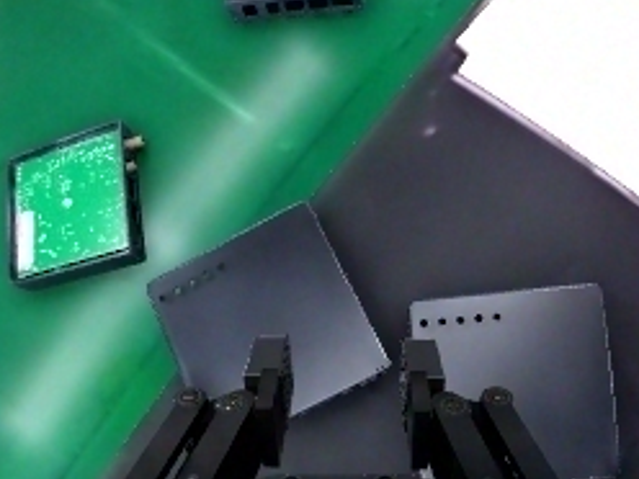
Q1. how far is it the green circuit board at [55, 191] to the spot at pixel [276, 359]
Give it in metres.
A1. 0.370 m

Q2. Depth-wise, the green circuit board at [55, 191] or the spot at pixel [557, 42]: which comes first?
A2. the spot at pixel [557, 42]

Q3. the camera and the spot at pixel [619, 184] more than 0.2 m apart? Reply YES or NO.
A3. YES

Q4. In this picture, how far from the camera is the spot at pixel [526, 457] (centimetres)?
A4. 10.6 cm

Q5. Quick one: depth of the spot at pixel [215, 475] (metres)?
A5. 0.106 m

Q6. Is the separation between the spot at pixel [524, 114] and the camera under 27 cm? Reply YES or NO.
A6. NO

